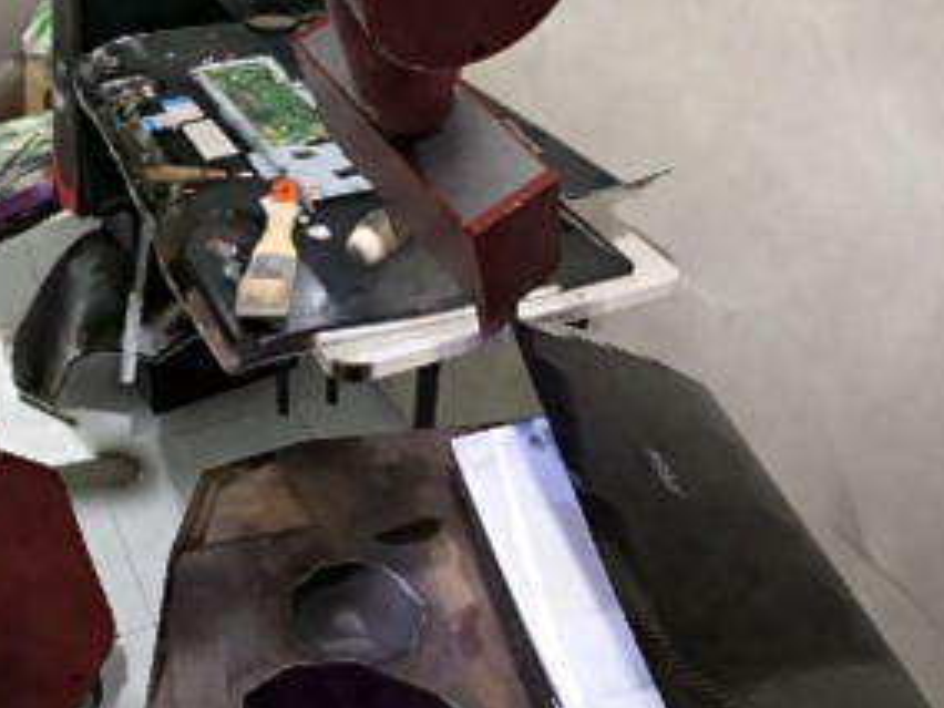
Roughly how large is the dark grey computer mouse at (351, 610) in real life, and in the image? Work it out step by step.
Actual span ≈ 10.1 cm
Opposite edges: (289, 603), (424, 620)
Apparent span = sqrt((424 - 289)^2 + (620 - 603)^2) = 136 px
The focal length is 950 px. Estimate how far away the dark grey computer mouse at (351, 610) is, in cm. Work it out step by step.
Depth = focal length * actual span / apparent span = 950 * 10.1 / 136 = 70.6 cm
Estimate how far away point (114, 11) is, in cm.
113.9
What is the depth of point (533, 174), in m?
0.364
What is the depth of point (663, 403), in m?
0.763
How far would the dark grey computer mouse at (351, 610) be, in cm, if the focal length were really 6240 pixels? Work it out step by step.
Depth = focal length * actual span / apparent span = 6240 * 10.1 / 136 = 463.4 cm
